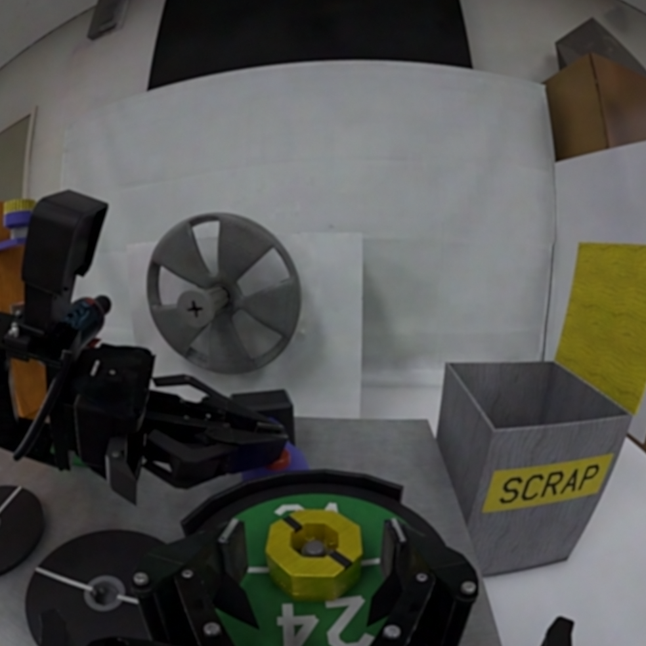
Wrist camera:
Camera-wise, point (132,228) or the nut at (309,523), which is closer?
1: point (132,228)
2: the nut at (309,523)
2: the nut at (309,523)
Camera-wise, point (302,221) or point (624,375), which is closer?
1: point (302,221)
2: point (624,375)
2: point (624,375)
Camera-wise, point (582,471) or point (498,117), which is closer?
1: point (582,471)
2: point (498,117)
1: point (582,471)
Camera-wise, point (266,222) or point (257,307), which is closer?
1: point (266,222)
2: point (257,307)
2: point (257,307)
